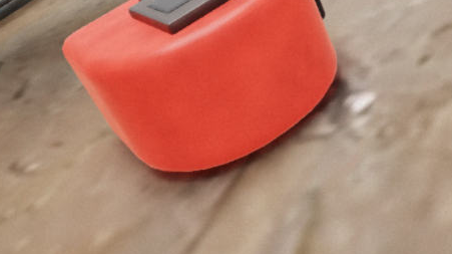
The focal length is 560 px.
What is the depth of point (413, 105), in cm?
13.5
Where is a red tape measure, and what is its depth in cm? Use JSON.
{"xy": [266, 70], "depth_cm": 13.6}
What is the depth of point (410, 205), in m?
0.11
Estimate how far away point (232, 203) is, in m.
0.13
